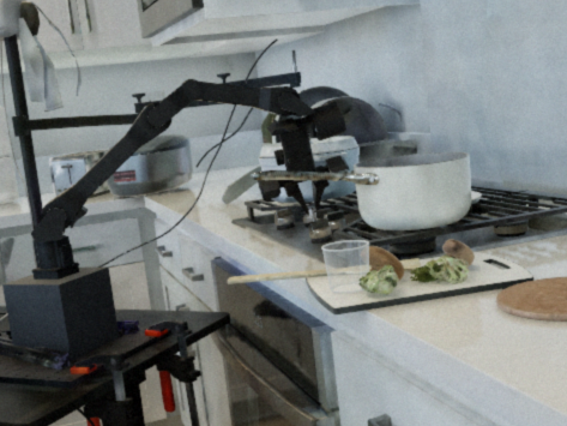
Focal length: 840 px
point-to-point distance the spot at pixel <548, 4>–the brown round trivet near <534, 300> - 0.83 m
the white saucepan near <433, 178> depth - 1.35 m
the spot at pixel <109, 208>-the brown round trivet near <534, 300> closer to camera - the brown round trivet near <534, 300>
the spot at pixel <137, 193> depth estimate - 2.87 m
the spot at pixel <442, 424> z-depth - 0.97 m
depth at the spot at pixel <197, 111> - 3.63 m
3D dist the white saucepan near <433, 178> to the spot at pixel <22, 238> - 1.87 m
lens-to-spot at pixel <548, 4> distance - 1.65 m
